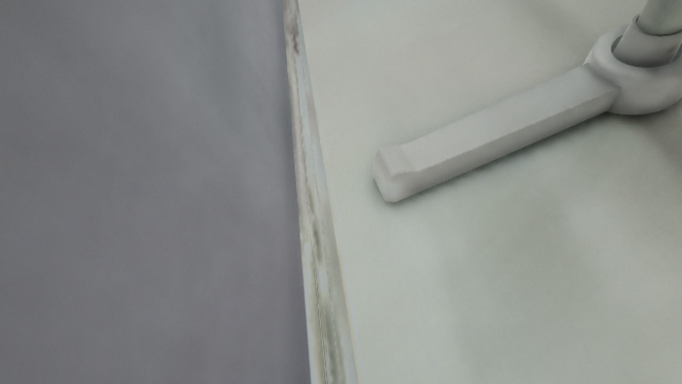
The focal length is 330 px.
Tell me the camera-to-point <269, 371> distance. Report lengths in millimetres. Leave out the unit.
167
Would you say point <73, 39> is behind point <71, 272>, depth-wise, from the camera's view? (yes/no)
yes
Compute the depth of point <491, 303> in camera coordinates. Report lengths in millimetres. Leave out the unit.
196
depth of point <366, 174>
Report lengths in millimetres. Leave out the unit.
269
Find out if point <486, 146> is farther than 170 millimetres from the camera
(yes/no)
yes
